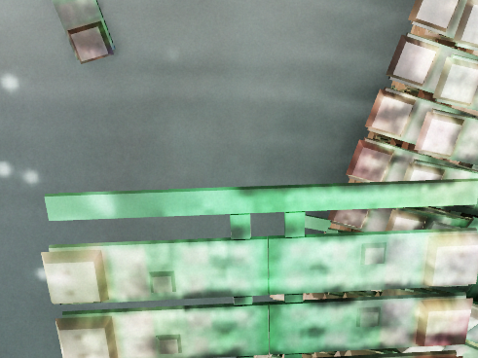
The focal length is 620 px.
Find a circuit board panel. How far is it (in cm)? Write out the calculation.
Location: (396, 259)
Edges: (56, 325), (471, 310)
Apparent size = √((471 - 56)² + (325 - 310)²) = 415 px
True size ≈ 6.5 cm
Depth = focal length × true size / apparent size = 620 × 6.5 / 415 = 9.7 cm
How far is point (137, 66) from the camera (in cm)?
15.9
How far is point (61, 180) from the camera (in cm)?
17.0
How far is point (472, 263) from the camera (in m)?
0.094
